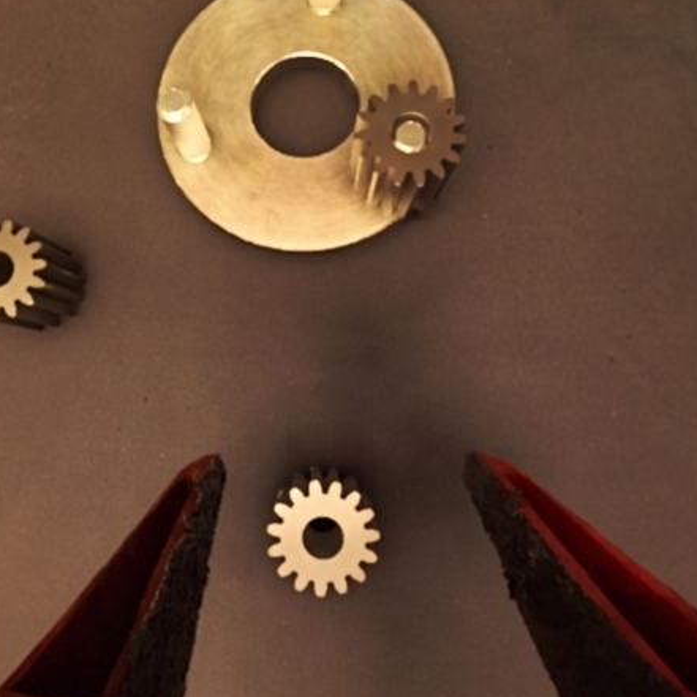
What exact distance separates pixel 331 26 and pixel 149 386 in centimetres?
18.8

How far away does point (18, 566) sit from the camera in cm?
13.8

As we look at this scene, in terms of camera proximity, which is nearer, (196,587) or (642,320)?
(196,587)

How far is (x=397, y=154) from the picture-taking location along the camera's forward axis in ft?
0.463

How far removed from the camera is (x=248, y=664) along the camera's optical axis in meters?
0.144

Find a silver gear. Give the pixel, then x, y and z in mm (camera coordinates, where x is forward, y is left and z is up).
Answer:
(283, 523), at (129, 27, -67)

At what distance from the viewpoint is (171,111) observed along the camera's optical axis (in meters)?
0.136

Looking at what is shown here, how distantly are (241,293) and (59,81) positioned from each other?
0.466 feet

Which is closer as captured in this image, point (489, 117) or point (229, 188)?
point (229, 188)

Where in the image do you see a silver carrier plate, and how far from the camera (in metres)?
[357,18], 0.177 metres

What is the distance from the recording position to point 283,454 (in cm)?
15.6

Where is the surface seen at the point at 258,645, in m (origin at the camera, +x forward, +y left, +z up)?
(0.145, 0.042, -0.130)

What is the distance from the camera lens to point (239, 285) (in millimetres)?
164

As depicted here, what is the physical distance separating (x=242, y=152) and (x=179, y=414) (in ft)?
0.405

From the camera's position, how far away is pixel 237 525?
0.494 ft

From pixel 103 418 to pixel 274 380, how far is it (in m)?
0.080

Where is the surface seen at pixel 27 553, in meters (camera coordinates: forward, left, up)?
(0.139, 0.147, -0.093)

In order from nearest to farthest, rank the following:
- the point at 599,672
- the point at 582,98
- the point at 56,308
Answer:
1. the point at 599,672
2. the point at 56,308
3. the point at 582,98

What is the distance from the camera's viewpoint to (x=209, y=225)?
166mm
